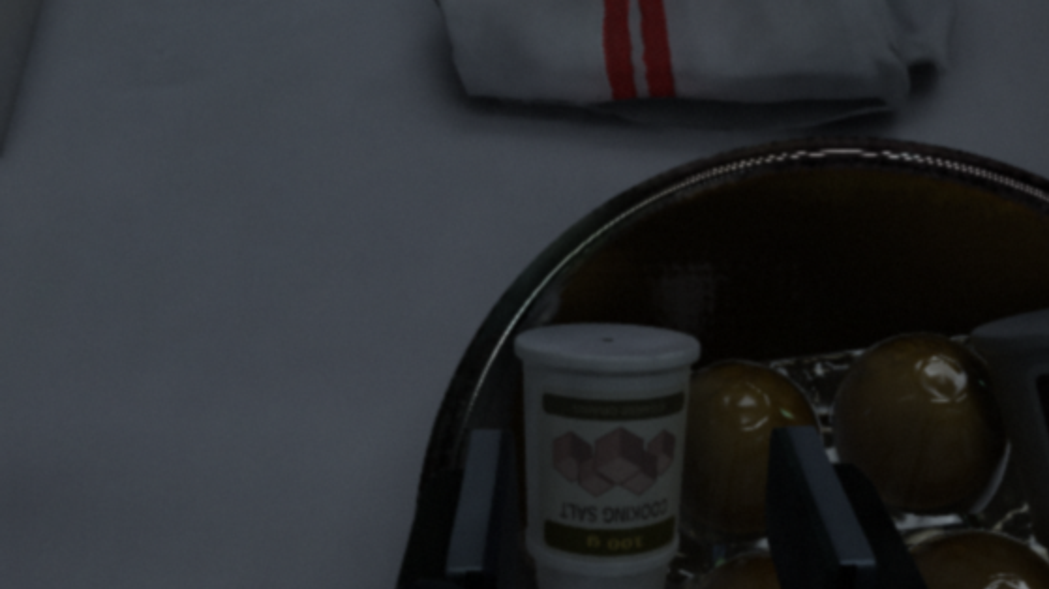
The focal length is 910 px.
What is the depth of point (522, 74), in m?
0.353
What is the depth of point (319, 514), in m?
0.286
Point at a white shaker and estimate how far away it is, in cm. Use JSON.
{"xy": [605, 511], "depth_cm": 20.1}
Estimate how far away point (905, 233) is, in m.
0.255
